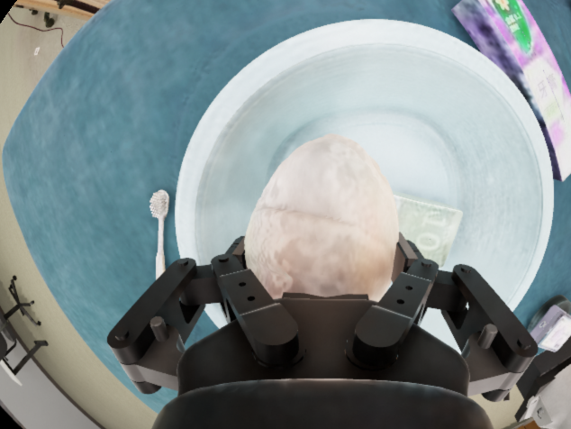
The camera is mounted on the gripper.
Find: distance between gripper tips and the white toothbrush at x=158, y=200. (Unit: cm) A rough figure will do. 16 centimeters
Robot, is the pale purple small box at x=556, y=328 under 30 centimeters from your finger tips? no
